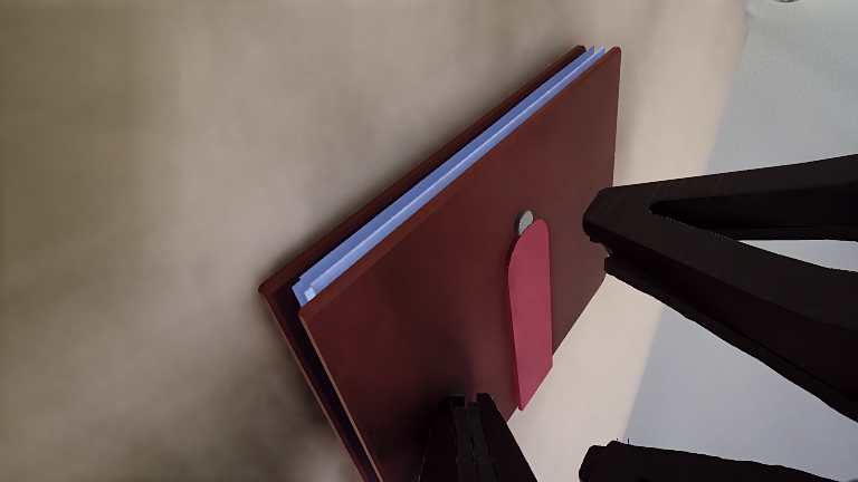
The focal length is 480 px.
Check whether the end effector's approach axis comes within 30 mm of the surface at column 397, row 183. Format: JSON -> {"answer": false}
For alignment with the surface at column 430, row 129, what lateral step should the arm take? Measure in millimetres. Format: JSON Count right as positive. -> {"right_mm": -7}
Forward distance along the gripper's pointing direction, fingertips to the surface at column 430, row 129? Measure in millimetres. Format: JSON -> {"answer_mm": 23}
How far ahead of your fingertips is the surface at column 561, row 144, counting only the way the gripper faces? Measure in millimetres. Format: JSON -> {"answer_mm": 38}
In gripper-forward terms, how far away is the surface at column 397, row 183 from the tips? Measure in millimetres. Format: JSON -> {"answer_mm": 13}
